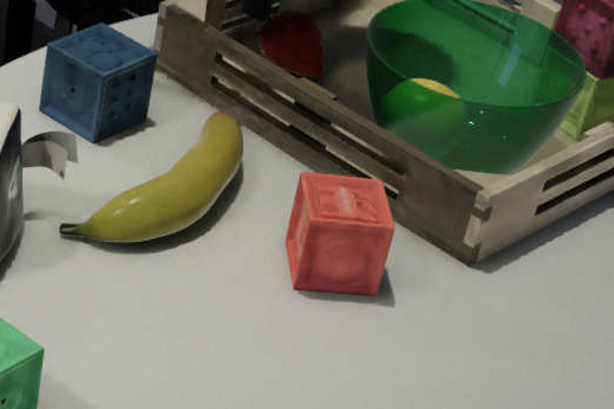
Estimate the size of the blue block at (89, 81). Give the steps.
Physical span ~ 7.5 cm
Opposite edges: (44, 74), (151, 92)
Span in the image = sqrt((151 - 44)**2 + (92 - 74)**2) = 109 px
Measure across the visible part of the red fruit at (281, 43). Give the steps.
Physical span ~ 4.7 cm
Opposite edges: (259, 43), (323, 43)
Span in the image = 323 - 259 = 64 px
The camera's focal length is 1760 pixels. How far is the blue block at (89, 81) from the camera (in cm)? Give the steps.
Distance = focal length * physical span / span in the image = 1760 * 7.5 / 109 = 121.1 cm
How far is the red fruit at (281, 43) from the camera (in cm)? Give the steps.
Distance = focal length * physical span / span in the image = 1760 * 4.7 / 64 = 129.2 cm
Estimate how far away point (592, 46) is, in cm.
125.6
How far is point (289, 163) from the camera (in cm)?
121.5
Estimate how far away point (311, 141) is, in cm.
121.1
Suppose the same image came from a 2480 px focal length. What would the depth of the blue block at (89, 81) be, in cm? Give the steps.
Distance = focal length * physical span / span in the image = 2480 * 7.5 / 109 = 170.6 cm
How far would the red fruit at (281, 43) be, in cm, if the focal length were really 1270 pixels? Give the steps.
Distance = focal length * physical span / span in the image = 1270 * 4.7 / 64 = 93.3 cm
